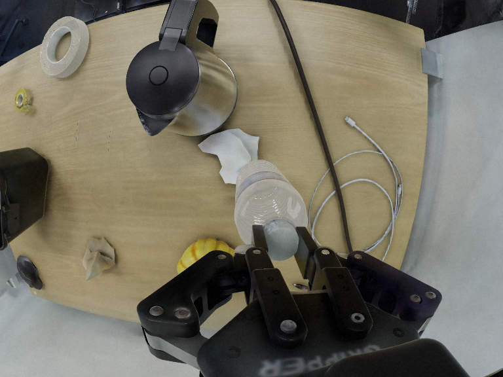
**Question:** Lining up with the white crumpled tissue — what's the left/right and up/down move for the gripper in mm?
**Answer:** Left: 39 mm and up: 34 mm

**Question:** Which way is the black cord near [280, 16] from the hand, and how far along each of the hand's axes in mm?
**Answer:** Right: 39 mm, up: 272 mm and forward: 226 mm

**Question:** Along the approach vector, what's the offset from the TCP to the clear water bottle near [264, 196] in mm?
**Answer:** ~22 mm

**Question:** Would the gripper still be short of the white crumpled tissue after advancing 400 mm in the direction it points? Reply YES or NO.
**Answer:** NO

